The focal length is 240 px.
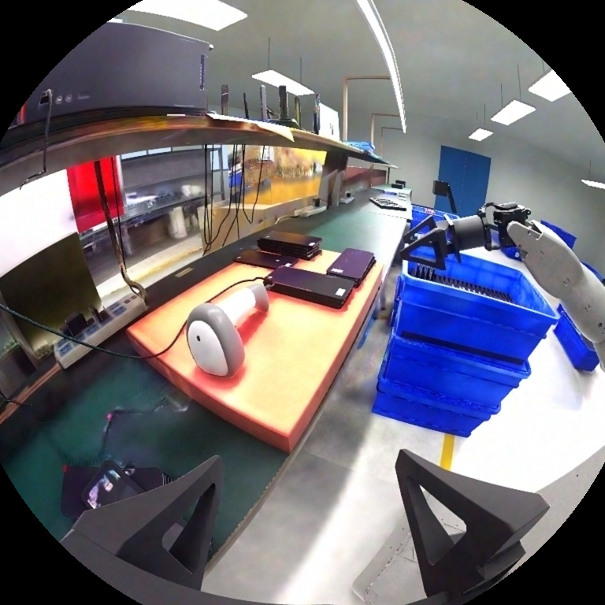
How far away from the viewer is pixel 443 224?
33.1cm

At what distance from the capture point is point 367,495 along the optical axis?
71.5 cm

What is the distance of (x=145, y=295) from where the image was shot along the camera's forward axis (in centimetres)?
53.3

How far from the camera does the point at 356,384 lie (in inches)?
48.28

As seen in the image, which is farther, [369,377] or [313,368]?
[369,377]

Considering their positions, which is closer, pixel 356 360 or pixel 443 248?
pixel 443 248

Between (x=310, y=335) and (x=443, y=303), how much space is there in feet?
1.673

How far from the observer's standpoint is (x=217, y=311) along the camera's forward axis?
25.3 cm

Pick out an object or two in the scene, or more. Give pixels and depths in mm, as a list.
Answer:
- stacked blue crates [447,391]: 807 mm
- black chargers [76,321]: 358 mm
- black phone [293,280]: 450 mm
- power strip [112,313]: 434 mm

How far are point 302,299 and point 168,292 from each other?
1.286 feet

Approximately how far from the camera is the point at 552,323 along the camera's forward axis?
1.491 ft

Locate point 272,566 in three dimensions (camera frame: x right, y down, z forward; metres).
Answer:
(-0.107, 0.957, 0.461)

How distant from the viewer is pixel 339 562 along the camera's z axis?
474mm

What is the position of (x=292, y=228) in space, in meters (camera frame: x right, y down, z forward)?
(-0.045, -0.340, 1.052)

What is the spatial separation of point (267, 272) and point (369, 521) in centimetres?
98.9

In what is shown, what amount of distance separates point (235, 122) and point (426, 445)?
138.1 cm

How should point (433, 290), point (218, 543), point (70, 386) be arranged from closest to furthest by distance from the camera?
point (218, 543)
point (70, 386)
point (433, 290)

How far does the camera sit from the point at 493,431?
2.785 feet
